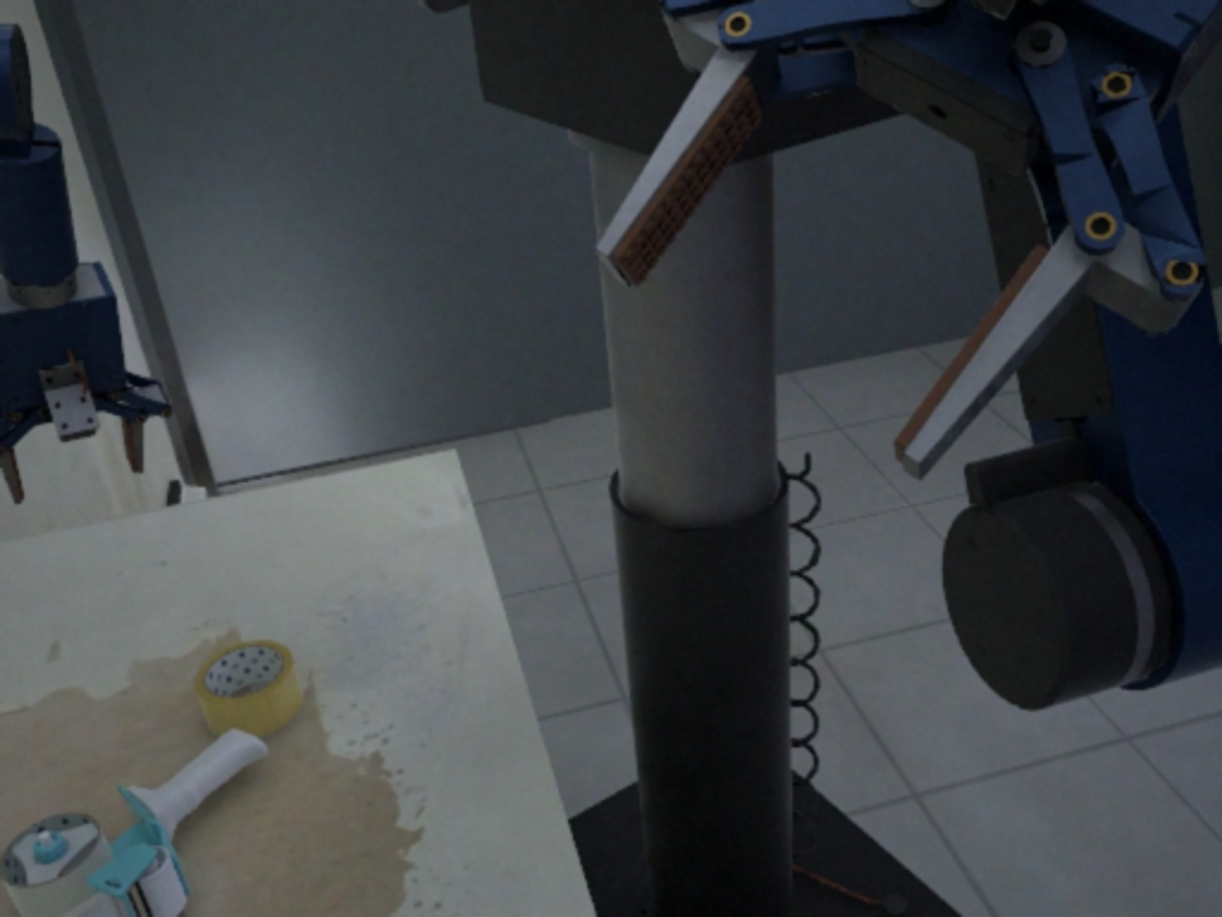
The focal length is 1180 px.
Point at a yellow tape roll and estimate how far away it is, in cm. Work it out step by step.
Pixel: (249, 667)
Opposite edges: (200, 706), (298, 673)
Apparent size = sqrt((298 - 200)^2 + (706 - 673)^2) = 103 px
Real size: about 9.6 cm
Distance = focal length * real size / apparent size = 1180 * 9.6 / 103 = 110.0 cm
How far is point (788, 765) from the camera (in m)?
1.176
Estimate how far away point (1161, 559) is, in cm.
39.3
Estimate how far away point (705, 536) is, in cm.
97.6
